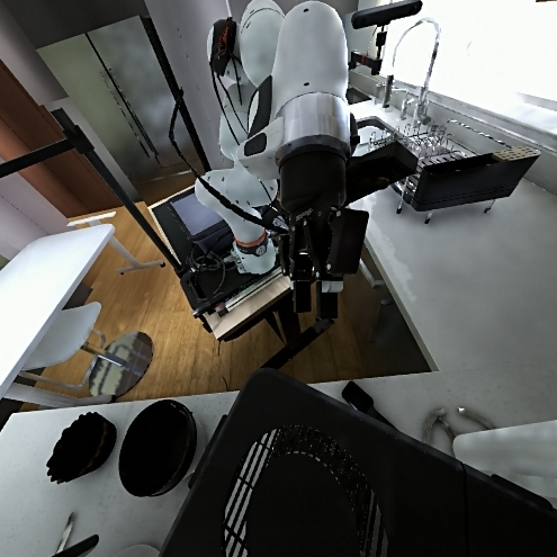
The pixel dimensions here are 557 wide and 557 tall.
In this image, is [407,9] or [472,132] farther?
[472,132]

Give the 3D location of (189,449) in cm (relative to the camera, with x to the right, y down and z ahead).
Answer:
(-16.8, 30.4, 41.2)

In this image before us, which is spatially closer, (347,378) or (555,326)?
(555,326)

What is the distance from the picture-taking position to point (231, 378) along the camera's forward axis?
4.811ft

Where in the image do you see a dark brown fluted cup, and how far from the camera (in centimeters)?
(98, 433), 53.5 centimeters

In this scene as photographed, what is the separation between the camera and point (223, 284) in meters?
0.828

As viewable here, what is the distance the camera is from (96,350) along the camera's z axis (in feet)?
4.601

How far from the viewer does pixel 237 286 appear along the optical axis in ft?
2.662

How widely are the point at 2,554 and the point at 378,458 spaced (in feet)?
2.547

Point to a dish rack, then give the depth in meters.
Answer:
(429, 186), 0.662 meters

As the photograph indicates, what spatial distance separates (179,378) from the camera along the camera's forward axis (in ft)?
4.957

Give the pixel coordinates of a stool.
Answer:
[117, 378]

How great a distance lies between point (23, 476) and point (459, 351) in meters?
1.046

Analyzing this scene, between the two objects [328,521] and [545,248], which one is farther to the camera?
[545,248]

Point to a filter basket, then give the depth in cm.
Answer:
(146, 443), 47.2 cm

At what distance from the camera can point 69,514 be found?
1.501 ft

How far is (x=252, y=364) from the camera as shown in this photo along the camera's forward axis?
1.503m

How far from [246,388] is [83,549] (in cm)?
43.7

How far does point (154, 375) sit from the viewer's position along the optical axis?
1548 millimetres

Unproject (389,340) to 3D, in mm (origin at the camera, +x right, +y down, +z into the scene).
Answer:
(380, 205, 814)

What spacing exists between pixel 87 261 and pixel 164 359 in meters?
0.855
